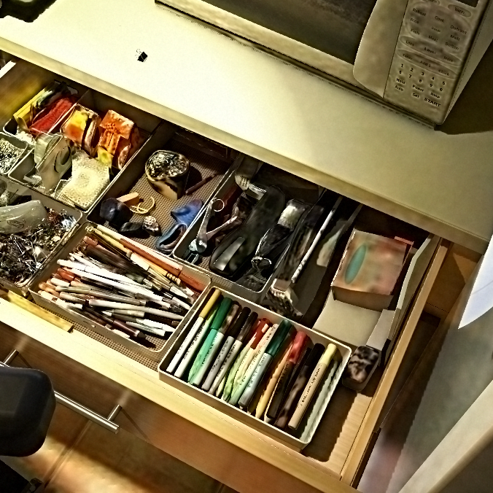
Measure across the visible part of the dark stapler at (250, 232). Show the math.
Real size ≈ 16.8 cm
Edge pixels: (215, 272), (284, 194)
Size in pixels = sqrt((284 - 215)^2 + (272 - 194)^2) = 104 px
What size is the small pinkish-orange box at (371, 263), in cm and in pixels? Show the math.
Real size ≈ 11.1 cm
Edge pixels: (356, 306), (382, 236)
Size in pixels = sqrt((382 - 356)^2 + (306 - 236)^2) = 75 px
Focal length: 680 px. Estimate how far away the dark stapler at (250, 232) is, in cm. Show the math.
Distance from the camera = focal length * real size / size in pixels = 680 * 16.8 / 104 = 109.8 cm
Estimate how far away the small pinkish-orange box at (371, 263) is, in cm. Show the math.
Distance from the camera = focal length * real size / size in pixels = 680 * 11.1 / 75 = 100.6 cm
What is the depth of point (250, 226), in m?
1.072
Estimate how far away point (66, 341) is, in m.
0.824
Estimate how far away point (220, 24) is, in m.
1.062
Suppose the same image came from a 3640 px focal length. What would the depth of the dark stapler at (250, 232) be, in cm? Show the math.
Distance from the camera = focal length * real size / size in pixels = 3640 * 16.8 / 104 = 588.0 cm
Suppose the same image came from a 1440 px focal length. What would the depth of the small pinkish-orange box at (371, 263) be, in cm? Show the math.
Distance from the camera = focal length * real size / size in pixels = 1440 * 11.1 / 75 = 213.1 cm
